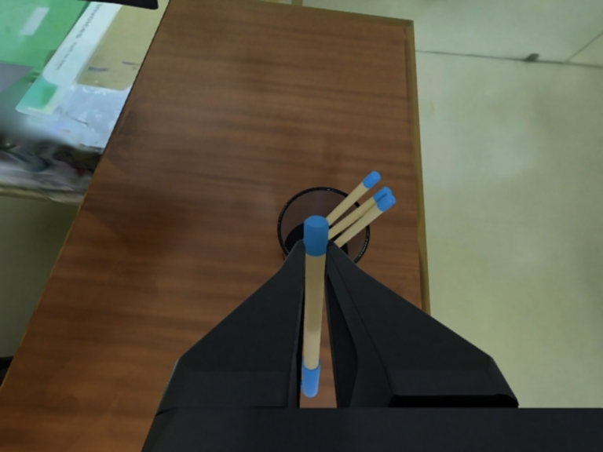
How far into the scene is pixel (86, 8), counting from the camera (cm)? Pixel (86, 8) sits 50.5 cm from the camera.
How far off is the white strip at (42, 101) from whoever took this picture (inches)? In this image, the depth of the white strip at (42, 101) is roughly 16.3 in.
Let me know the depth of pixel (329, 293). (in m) The camera sees pixel (329, 293) at a depth of 0.104 m.
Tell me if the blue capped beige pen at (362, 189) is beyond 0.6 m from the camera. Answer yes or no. no
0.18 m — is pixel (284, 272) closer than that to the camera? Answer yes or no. yes
